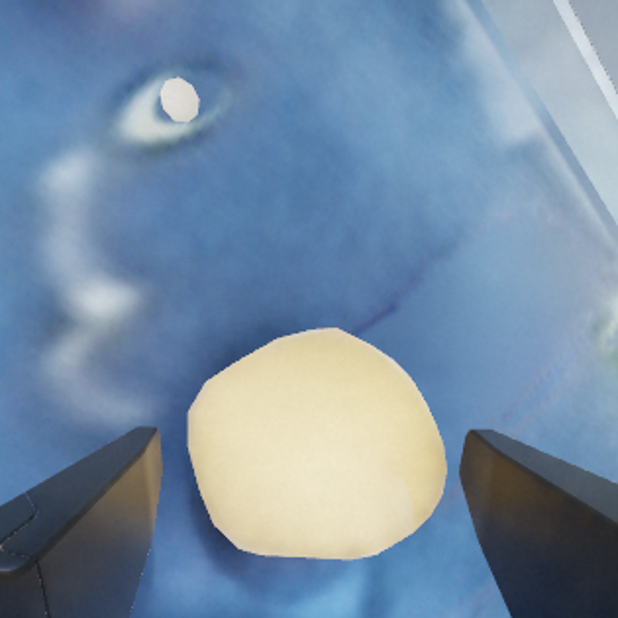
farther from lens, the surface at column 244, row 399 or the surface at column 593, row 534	surface at column 244, row 399
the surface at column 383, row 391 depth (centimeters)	10.1
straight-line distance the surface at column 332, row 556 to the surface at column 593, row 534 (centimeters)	4.2
